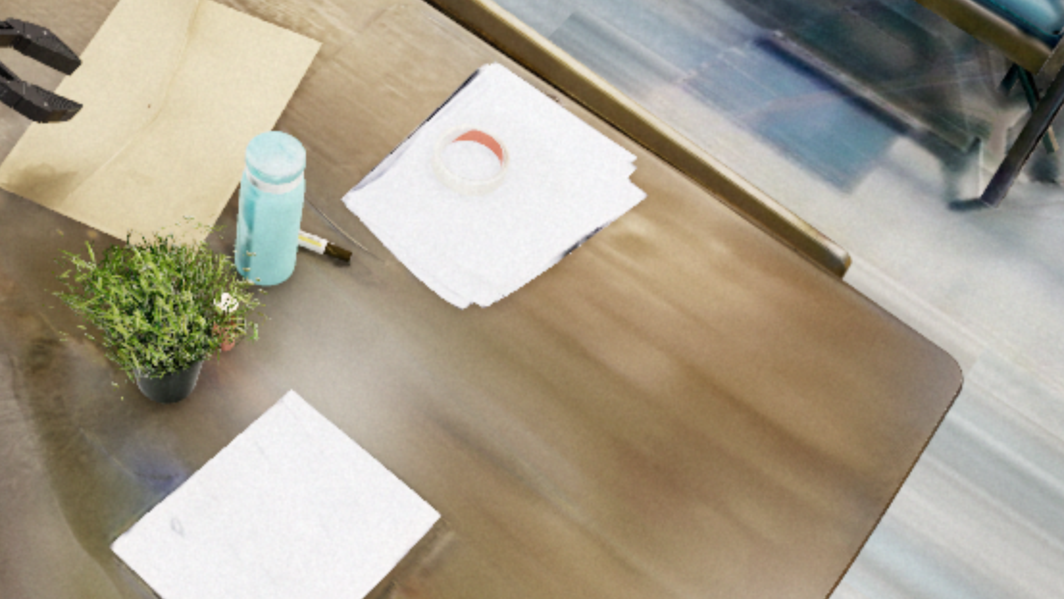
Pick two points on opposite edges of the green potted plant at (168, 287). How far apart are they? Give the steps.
True size ≈ 14.2 cm
Endpoints: (106, 341), (211, 252)
Size in pixels = sqrt((211 - 106)^2 + (341 - 252)^2) = 138 px
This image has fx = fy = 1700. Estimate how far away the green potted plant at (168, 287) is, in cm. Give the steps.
Depth = focal length * true size / size in pixels = 1700 * 14.2 / 138 = 174.9 cm
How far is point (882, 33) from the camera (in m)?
3.391
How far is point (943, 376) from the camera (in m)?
2.053
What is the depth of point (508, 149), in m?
2.112
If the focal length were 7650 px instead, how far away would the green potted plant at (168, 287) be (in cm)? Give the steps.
Depth = focal length * true size / size in pixels = 7650 * 14.2 / 138 = 787.2 cm
